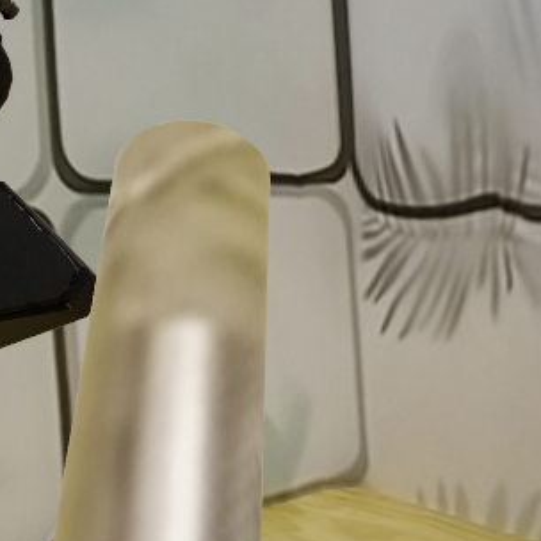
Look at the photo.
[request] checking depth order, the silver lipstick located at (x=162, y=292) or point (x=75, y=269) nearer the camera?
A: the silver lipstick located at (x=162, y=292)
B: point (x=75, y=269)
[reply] A
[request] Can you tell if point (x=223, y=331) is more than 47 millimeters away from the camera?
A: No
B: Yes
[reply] B
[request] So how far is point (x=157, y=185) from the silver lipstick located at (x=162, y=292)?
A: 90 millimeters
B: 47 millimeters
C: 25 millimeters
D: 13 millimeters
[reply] D
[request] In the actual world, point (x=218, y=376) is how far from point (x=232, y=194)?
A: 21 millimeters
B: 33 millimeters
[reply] A
